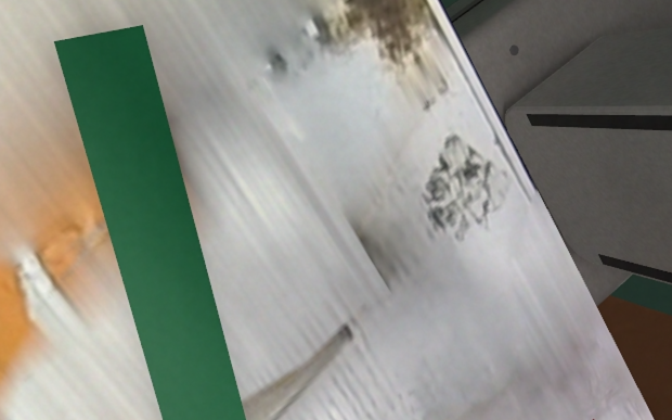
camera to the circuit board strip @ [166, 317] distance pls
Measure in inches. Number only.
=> 10.8
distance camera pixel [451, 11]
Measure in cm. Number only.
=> 98.8
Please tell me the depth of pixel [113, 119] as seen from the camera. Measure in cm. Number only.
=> 25.8
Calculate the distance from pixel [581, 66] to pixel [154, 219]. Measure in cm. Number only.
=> 64.8
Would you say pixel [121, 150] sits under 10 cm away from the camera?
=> no
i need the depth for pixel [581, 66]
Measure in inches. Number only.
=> 31.5
